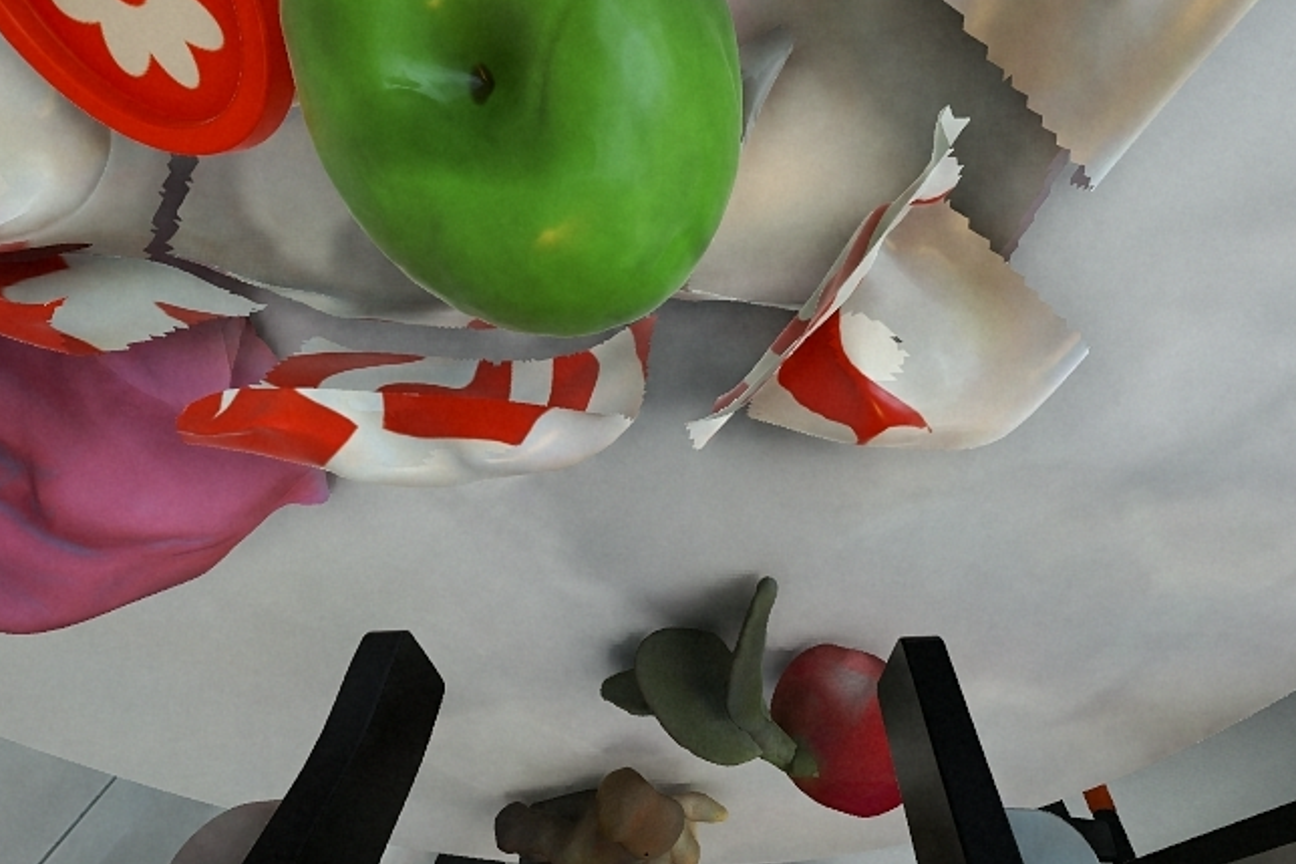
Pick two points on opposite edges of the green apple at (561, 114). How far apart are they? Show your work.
Physical size ≈ 6.9 cm
Opposite edges: (301, 114), (742, 114)
Size in pixels = 742 − 301 = 441 px
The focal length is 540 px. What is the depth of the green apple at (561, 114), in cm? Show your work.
Distance from the camera = focal length × physical size ÷ size in pixels = 540 × 6.9 ÷ 441 = 8.4 cm
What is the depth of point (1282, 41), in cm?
12.9
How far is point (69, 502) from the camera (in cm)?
16.6
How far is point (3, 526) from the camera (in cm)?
17.1
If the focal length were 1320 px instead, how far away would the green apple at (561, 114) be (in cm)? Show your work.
Distance from the camera = focal length × physical size ÷ size in pixels = 1320 × 6.9 ÷ 441 = 20.7 cm
